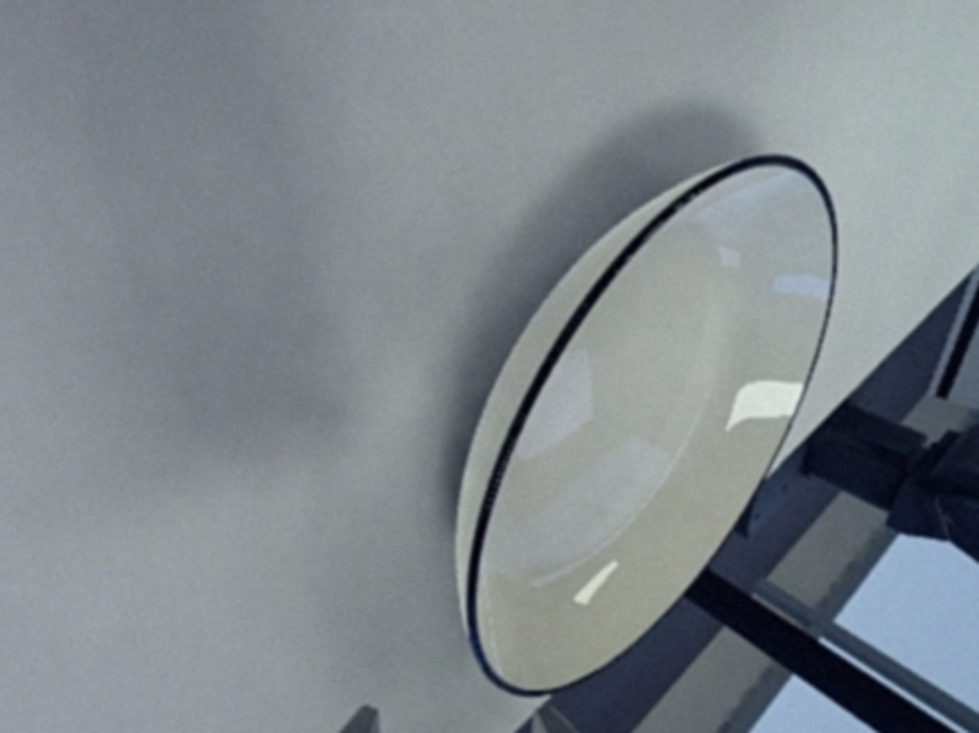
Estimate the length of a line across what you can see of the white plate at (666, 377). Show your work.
Real span ≈ 16.8 cm
Opposite edges: (483, 674), (792, 158)
Span in pixels = √((792 − 483)² + (674 − 158)²) = 601 px
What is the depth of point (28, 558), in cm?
11.8
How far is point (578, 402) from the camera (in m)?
0.20
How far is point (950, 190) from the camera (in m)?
0.41
